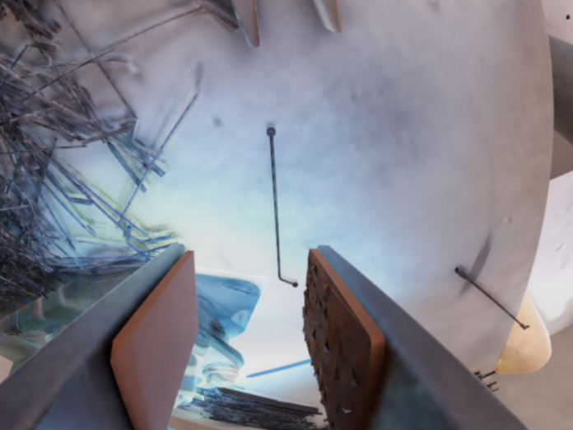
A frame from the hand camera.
* **fingertip-to-thin dark wire seen at column 269, row 133 lateral offset:** 0.006 m right.
* **the thin dark wire seen at column 269, row 133 z-depth:** 0.098 m.
* **point column 367, row 74 L-R distance from jaws:** 0.037 m right.
* **point column 367, row 74 camera range:** 0.082 m.
